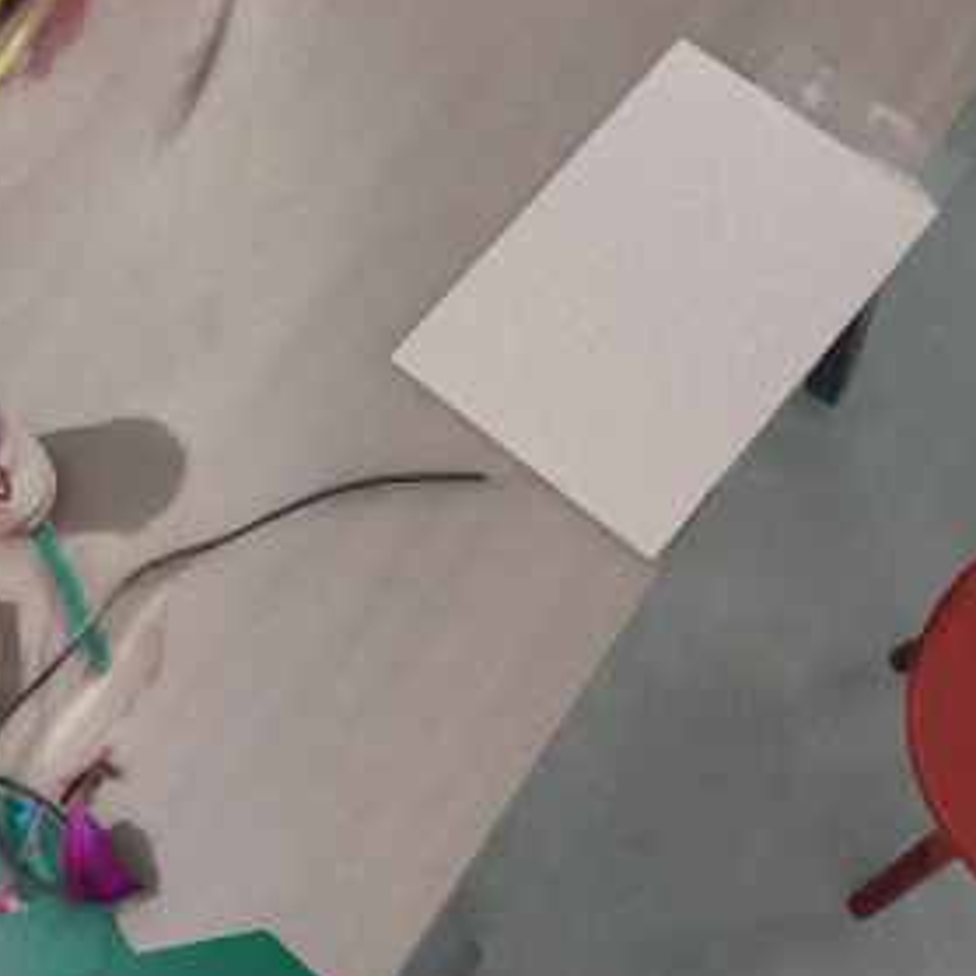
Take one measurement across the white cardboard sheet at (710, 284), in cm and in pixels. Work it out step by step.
Physical span ≈ 21.1 cm
Opposite edges: (564, 164), (811, 367)
Span in the image = √((811 − 564)² + (367 − 164)²) = 320 px
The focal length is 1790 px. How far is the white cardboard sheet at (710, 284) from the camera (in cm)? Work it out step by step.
Depth = focal length × physical span ÷ span in the image = 1790 × 21.1 ÷ 320 = 118.0 cm
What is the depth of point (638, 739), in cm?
178.0
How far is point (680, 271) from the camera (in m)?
1.14
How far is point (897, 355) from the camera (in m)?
1.93
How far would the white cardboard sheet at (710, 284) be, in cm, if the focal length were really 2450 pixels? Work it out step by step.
Depth = focal length × physical span ÷ span in the image = 2450 × 21.1 ÷ 320 = 161.5 cm
